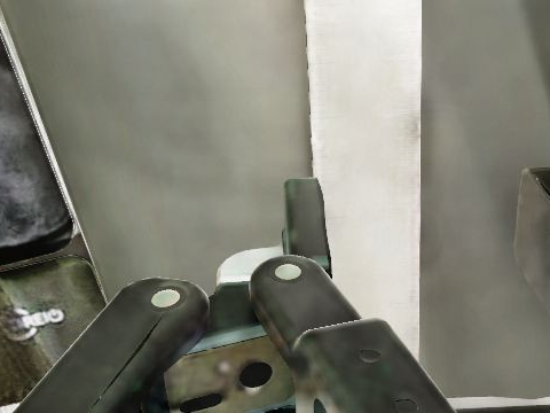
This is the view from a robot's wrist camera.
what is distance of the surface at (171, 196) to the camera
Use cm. 19.0 centimeters
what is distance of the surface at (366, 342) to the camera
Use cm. 9.5 centimeters
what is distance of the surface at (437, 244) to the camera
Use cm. 19.8 centimeters
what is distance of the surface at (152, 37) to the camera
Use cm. 17.4 centimeters
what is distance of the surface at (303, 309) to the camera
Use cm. 11.1 centimeters
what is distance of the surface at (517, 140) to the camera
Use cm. 18.8 centimeters
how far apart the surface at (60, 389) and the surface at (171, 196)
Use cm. 9.7 centimeters
